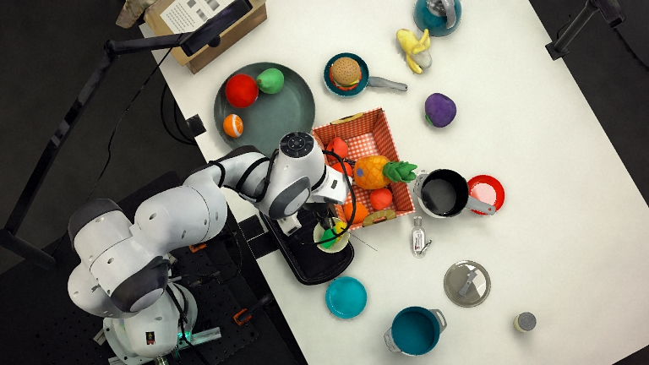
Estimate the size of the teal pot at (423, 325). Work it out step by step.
True size ≈ 11.9 cm
Edges: (394, 318), (436, 343)
Size in pixels = √((436 − 394)² + (343 − 318)²) = 49 px
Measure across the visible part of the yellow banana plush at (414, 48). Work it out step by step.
True size ≈ 10.4 cm
Edges: (412, 32), (417, 74)
Size in pixels = √((417 − 412)² + (74 − 32)²) = 42 px
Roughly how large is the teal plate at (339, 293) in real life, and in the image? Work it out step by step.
True size ≈ 10.0 cm
Edges: (346, 276), (346, 318)
Size in pixels = 318 − 276 = 42 px
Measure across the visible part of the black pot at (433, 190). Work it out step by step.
True size ≈ 10.9 cm
Edges: (453, 170), (455, 215)
Size in pixels = √((455 − 453)² + (215 − 170)²) = 45 px
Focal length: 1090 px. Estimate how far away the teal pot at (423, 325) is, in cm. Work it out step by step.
Depth = focal length × true size / size in pixels = 1090 × 11.9 / 49 = 264.7 cm
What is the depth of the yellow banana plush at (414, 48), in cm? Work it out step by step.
Depth = focal length × true size / size in pixels = 1090 × 10.4 / 42 = 269.9 cm
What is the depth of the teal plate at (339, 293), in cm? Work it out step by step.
Depth = focal length × true size / size in pixels = 1090 × 10.0 / 42 = 259.5 cm
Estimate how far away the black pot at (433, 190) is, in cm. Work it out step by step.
Depth = focal length × true size / size in pixels = 1090 × 10.9 / 45 = 264.0 cm
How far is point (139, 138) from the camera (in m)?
3.462
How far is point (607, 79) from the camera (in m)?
3.515
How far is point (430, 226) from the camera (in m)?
2.635
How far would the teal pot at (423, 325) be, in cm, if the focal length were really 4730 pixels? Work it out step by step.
Depth = focal length × true size / size in pixels = 4730 × 11.9 / 49 = 1148.7 cm
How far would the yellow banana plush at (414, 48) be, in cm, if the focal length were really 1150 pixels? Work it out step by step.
Depth = focal length × true size / size in pixels = 1150 × 10.4 / 42 = 284.8 cm
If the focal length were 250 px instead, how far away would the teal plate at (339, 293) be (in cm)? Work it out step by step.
Depth = focal length × true size / size in pixels = 250 × 10.0 / 42 = 59.5 cm
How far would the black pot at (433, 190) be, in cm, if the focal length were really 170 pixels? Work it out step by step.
Depth = focal length × true size / size in pixels = 170 × 10.9 / 45 = 41.2 cm
